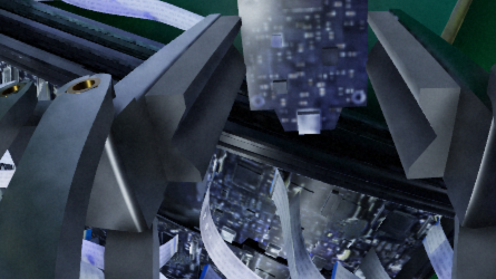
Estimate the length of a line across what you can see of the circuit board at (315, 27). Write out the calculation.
True size ≈ 4.1 cm
Opposite edges: (240, 31), (367, 25)
Apparent size = √((367 - 240)² + (31 - 25)²) = 127 px
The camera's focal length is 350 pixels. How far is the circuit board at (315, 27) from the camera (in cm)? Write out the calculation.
Distance = focal length × true size / apparent size = 350 × 4.1 / 127 = 11.3 cm
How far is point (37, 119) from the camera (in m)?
0.048
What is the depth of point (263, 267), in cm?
20.3
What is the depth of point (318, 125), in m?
0.124
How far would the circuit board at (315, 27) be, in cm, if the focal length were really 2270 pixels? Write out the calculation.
Distance = focal length × true size / apparent size = 2270 × 4.1 / 127 = 73.3 cm
